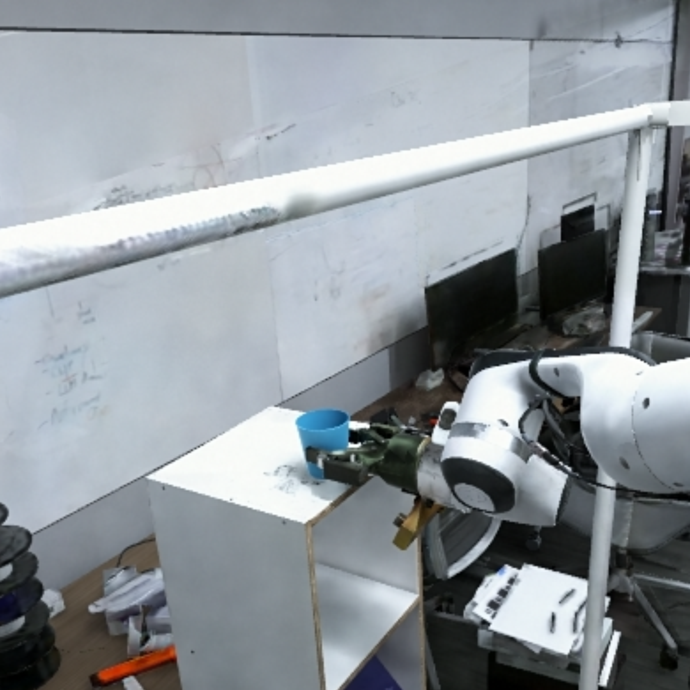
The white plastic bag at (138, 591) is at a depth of 1.8 meters.
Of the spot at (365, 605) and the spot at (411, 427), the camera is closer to the spot at (365, 605).
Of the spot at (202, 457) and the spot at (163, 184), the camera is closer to the spot at (202, 457).
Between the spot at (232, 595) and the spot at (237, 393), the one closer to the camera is the spot at (232, 595).
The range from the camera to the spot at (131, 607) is 1.8 meters.
